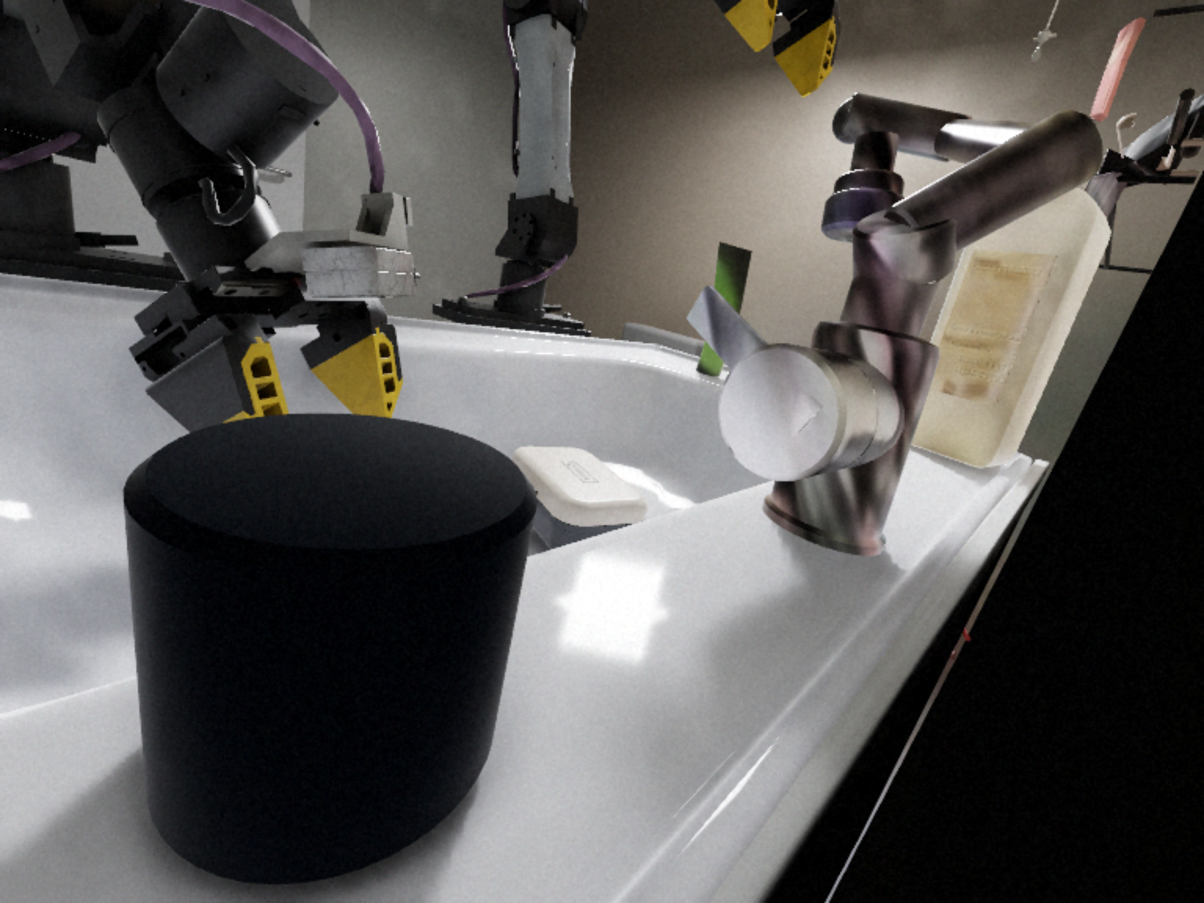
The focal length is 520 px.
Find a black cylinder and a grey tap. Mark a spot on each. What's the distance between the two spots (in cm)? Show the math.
Black cylinder: pixel (312, 566), depth ~ 5.3 cm
Grey tap: pixel (817, 398), depth ~ 16.5 cm
Difference across the image ~ 10.2 cm
Depth difference = 16.5 - 5.3 = 11.2 cm
Total distance = sqrt(difference across the image**2 + depth difference**2) = sqrt(10.2**2 + 11.2**2) = 15.1 cm
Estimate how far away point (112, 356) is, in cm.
31.6
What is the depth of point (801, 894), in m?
0.545
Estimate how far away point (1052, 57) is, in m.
1.354
